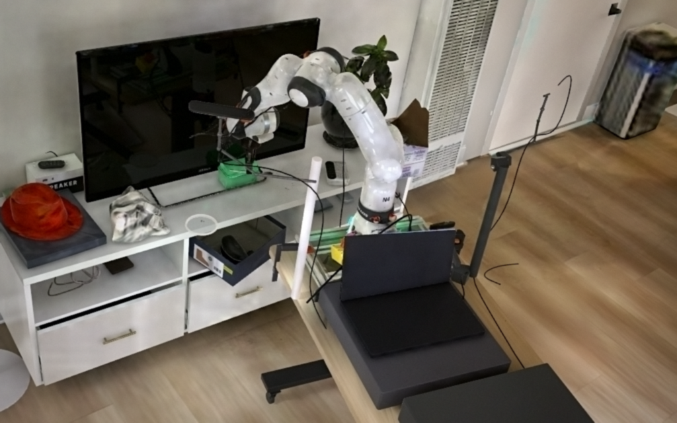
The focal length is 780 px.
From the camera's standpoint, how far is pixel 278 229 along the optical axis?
3108mm

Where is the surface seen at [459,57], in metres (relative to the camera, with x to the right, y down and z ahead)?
(0.588, -0.749, 3.797)

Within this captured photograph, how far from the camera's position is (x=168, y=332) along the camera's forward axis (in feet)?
9.90

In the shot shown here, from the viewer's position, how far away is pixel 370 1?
343.6 cm

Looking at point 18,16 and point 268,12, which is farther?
point 268,12

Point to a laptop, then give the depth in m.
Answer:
(399, 276), 2.391 m

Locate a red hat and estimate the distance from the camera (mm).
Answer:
(51, 217), 2622 mm

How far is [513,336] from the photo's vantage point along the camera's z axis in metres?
2.46

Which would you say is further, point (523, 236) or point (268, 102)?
point (523, 236)

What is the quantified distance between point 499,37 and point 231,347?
7.264 feet

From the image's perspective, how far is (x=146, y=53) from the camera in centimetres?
261.4

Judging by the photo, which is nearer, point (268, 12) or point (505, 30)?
point (268, 12)

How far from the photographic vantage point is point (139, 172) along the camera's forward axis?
2.86 metres

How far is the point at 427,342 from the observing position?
2251 millimetres

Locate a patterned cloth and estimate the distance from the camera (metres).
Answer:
(127,221), 2.678 metres

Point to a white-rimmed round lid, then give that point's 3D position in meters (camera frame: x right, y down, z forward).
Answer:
(205, 221), at (-0.488, 0.038, 2.868)

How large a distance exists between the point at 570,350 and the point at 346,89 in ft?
6.08

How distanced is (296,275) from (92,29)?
1.13 meters

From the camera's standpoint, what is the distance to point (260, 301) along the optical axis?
3.24 metres

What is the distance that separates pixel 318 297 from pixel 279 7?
131.2cm

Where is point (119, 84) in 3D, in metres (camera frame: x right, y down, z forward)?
(-0.734, -0.427, 2.616)
